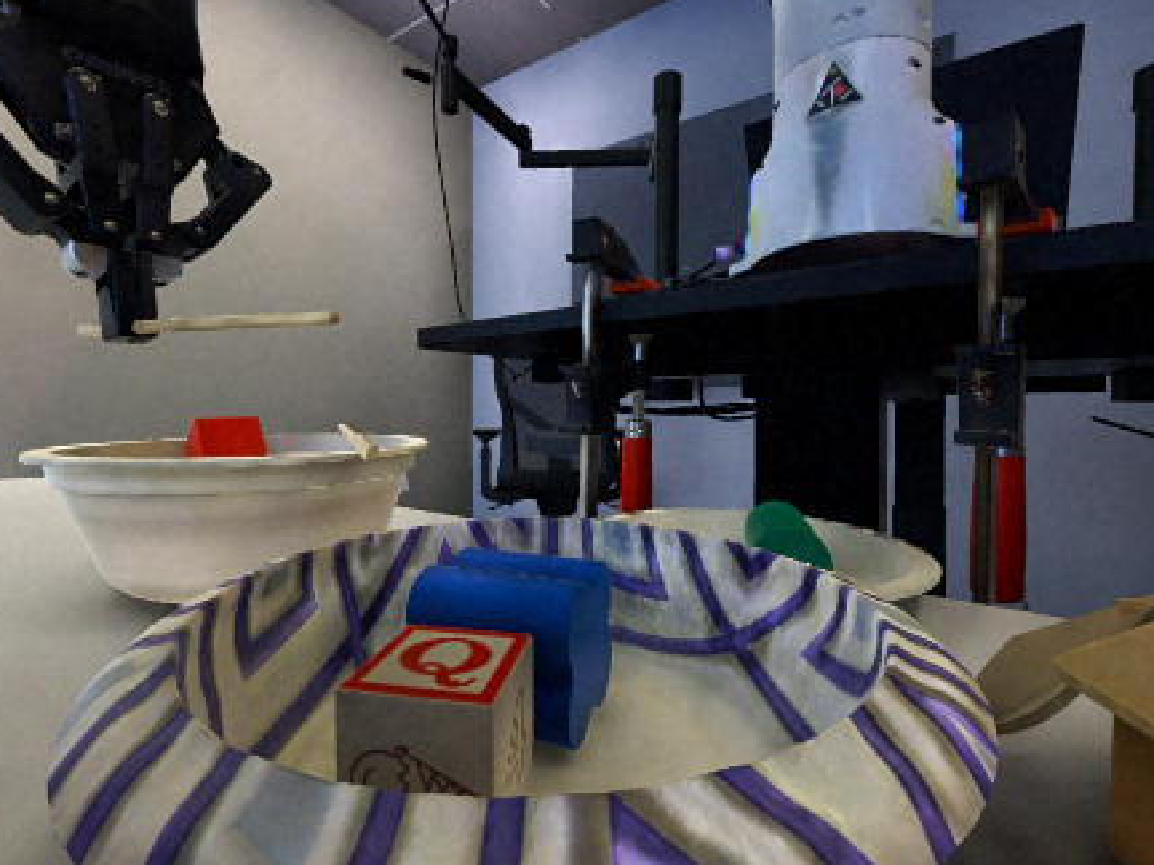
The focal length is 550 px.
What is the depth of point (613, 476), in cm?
203.7
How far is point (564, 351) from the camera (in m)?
0.475
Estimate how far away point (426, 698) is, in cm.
8.6
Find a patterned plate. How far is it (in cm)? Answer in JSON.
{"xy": [800, 780], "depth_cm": 5.6}
